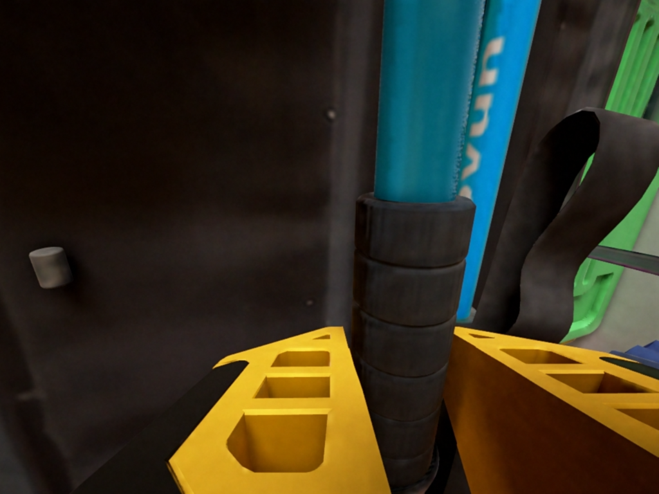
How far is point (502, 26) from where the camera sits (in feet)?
0.300

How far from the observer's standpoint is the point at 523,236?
8.3 cm

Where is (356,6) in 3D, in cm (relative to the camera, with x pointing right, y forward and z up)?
(0.9, 9.0, 8.2)

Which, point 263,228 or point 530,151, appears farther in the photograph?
point 530,151

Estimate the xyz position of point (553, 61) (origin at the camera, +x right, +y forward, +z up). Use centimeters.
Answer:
(10.7, 12.6, 8.9)

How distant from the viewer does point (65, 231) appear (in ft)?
0.266

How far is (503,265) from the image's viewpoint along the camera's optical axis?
0.278ft

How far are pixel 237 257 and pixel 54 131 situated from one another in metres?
0.061

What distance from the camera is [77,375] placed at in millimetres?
95

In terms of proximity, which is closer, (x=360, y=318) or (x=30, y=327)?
(x=360, y=318)

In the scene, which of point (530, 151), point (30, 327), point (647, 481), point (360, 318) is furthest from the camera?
point (530, 151)

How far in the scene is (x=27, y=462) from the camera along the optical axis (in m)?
0.098

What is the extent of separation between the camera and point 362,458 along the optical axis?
0.082 ft

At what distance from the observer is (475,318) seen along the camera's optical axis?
8.9 cm

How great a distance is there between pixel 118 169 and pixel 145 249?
0.026 m

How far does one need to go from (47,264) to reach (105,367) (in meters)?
0.046
